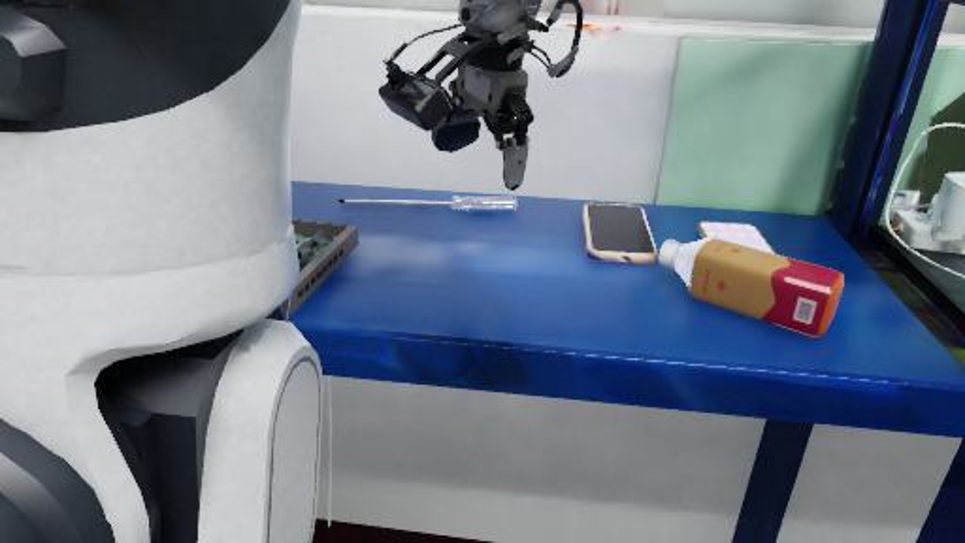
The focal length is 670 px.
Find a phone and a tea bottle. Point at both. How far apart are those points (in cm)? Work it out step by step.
Phone: pixel (621, 244), depth ≈ 81.2 cm
Tea bottle: pixel (758, 291), depth ≈ 67.1 cm
Gap across the image ≈ 12.0 cm
Depth gap = 81.2 − 67.1 = 14.1 cm
Straight-line distance = √(gap across the image² + depth gap²) = √(12.0² + 14.1²) = 18.5 cm
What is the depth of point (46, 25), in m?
0.283
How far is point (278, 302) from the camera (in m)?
0.397
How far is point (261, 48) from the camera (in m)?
0.351
